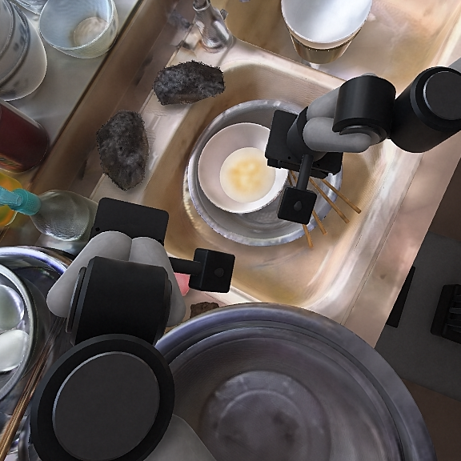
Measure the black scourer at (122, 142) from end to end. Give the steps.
Actual size ≈ 12.8 cm
Endpoints: (117, 110), (131, 188)
Size in pixels = √((131 - 117)² + (188 - 110)²) = 79 px
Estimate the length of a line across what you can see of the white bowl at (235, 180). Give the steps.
Actual size ≈ 16.0 cm
Endpoints: (221, 129), (259, 209)
Size in pixels = √((259 - 221)² + (209 - 129)²) = 89 px
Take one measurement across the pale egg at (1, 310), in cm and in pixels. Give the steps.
Actual size ≈ 5.5 cm
Endpoints: (1, 284), (1, 330)
Size in pixels = 330 - 284 = 46 px
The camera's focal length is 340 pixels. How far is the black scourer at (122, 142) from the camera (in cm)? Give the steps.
Depth = focal length · actual size / size in pixels = 340 · 12.8 / 79 = 55.1 cm
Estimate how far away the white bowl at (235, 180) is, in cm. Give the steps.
Depth = focal length · actual size / size in pixels = 340 · 16.0 / 89 = 61.1 cm
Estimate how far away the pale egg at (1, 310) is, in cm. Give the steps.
Depth = focal length · actual size / size in pixels = 340 · 5.5 / 46 = 40.7 cm
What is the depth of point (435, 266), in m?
1.05
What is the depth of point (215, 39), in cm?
54.9
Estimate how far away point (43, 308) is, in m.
0.41
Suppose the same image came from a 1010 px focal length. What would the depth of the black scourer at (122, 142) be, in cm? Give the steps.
Depth = focal length · actual size / size in pixels = 1010 · 12.8 / 79 = 163.6 cm
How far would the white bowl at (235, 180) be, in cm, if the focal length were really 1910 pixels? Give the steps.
Depth = focal length · actual size / size in pixels = 1910 · 16.0 / 89 = 343.4 cm
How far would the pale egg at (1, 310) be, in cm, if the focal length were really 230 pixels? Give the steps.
Depth = focal length · actual size / size in pixels = 230 · 5.5 / 46 = 27.5 cm
